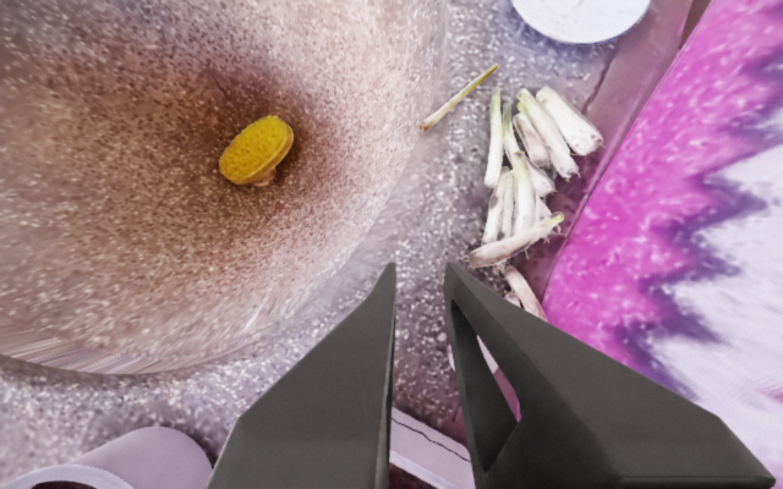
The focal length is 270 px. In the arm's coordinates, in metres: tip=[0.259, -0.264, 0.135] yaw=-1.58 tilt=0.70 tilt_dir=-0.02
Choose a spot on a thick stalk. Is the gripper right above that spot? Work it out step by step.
Thick stalk: at (571, 131)
Going straight down, the gripper lands at: (406, 272)
Offset right in the picture ≈ 0.114 m
Offset up in the picture ≈ 0.097 m
Picture right, in the arm's axes = (cos(yaw), sin(yaw)) = (cos(-1.58), sin(-1.58)) = (-0.009, -1.000)
Picture up, in the arm's axes = (-sin(yaw), cos(yaw)) = (1.000, -0.009)
Move = offset right × picture right + offset up × picture up = 0.114 × (-0.009, -1.000) + 0.097 × (1.000, -0.009) = (0.096, -0.115) m
Goal = tip + move = (0.259, -0.264) + (0.096, -0.115) = (0.355, -0.379) m
Length of the move = √(0.096² + (-0.115)²) = 0.150 m
Lined up (within 0.02 m)? 0.150 ≥ 0.02, so no
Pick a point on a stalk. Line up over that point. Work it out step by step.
Stalk: at (430, 120)
Going straight down, the gripper lands at: (406, 272)
Offset right in the picture ≈ 0.016 m
Offset up in the picture ≈ 0.107 m
Picture right, in the arm's axes = (cos(yaw), sin(yaw)) = (cos(-1.58), sin(-1.58)) = (-0.009, -1.000)
Picture up, in the arm's axes = (-sin(yaw), cos(yaw)) = (1.000, -0.009)
Move = offset right × picture right + offset up × picture up = 0.016 × (-0.009, -1.000) + 0.107 × (1.000, -0.009) = (0.107, -0.017) m
Goal = tip + move = (0.259, -0.264) + (0.107, -0.017) = (0.366, -0.281) m
Length of the move = √(0.107² + (-0.017)²) = 0.108 m
Lined up to begin with (within 0.02 m)? 0.108 ≥ 0.02, so no
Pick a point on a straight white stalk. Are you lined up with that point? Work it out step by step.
Straight white stalk: at (494, 175)
Going straight down, the gripper lands at: (406, 272)
Offset right in the picture ≈ 0.060 m
Offset up in the picture ≈ 0.067 m
Picture right, in the arm's axes = (cos(yaw), sin(yaw)) = (cos(-1.58), sin(-1.58)) = (-0.009, -1.000)
Picture up, in the arm's axes = (-sin(yaw), cos(yaw)) = (1.000, -0.009)
Move = offset right × picture right + offset up × picture up = 0.060 × (-0.009, -1.000) + 0.067 × (1.000, -0.009) = (0.066, -0.061) m
Goal = tip + move = (0.259, -0.264) + (0.066, -0.061) = (0.325, -0.325) m
Length of the move = √(0.066² + (-0.061)²) = 0.090 m
Lined up (within 0.02 m)? 0.090 ≥ 0.02, so no
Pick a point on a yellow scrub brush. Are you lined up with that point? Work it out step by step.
Yellow scrub brush: at (262, 133)
Going straight down, the gripper lands at: (406, 272)
Offset right in the picture ≈ -0.202 m
Offset up in the picture ≈ 0.203 m
Picture right, in the arm's axes = (cos(yaw), sin(yaw)) = (cos(-1.58), sin(-1.58)) = (-0.009, -1.000)
Picture up, in the arm's axes = (-sin(yaw), cos(yaw)) = (1.000, -0.009)
Move = offset right × picture right + offset up × picture up = -0.202 × (-0.009, -1.000) + 0.203 × (1.000, -0.009) = (0.205, 0.200) m
Goal = tip + move = (0.259, -0.264) + (0.205, 0.200) = (0.464, -0.064) m
Length of the move = √(0.205² + 0.200²) = 0.286 m
Lined up (within 0.02 m)? 0.286 ≥ 0.02, so no
